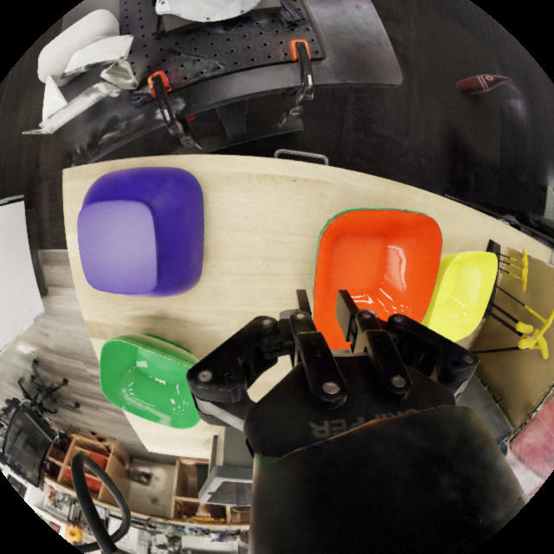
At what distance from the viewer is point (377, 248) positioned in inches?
13.59

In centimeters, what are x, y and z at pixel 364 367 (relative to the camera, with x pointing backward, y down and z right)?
(-8.7, 3.8, 3.7)

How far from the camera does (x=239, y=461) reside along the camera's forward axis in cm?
37.0

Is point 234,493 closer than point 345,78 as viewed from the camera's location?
No

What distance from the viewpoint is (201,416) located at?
0.085 m

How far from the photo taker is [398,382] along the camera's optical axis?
0.070 meters

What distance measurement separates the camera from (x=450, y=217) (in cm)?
35.8

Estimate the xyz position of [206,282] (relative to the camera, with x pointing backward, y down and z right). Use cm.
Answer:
(-34.4, 0.9, -10.8)

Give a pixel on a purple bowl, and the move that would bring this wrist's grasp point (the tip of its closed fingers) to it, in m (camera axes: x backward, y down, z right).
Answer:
(152,255), offset (-0.063, -0.042, -0.171)

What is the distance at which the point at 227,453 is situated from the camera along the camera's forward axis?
1.251 ft

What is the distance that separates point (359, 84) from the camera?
0.274 metres

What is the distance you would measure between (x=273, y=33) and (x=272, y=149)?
2.879ft

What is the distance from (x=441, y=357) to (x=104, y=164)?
42.3 centimetres

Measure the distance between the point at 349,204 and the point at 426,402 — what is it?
31.0cm

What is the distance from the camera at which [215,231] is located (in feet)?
1.040

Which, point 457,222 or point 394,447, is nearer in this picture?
point 394,447

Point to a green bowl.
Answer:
[131, 376]

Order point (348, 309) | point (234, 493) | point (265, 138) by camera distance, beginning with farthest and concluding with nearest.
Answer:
point (265, 138) → point (234, 493) → point (348, 309)

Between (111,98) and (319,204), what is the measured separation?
15.25 inches
